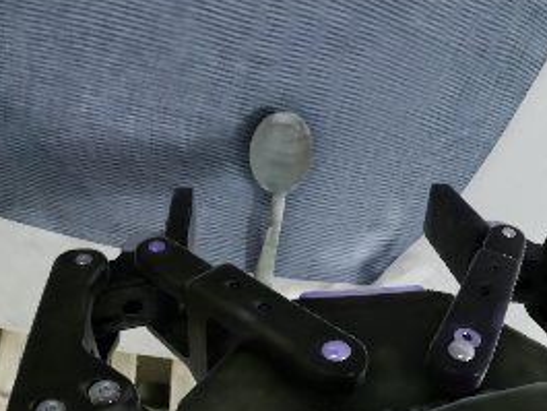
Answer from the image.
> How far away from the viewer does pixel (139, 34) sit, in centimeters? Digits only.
19.3
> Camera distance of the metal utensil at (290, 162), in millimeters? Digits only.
243
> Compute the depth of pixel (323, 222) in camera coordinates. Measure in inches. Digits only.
11.1
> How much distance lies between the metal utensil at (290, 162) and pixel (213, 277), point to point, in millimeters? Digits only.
153
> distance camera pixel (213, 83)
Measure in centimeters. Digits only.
21.4
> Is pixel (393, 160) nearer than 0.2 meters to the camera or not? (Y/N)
N.
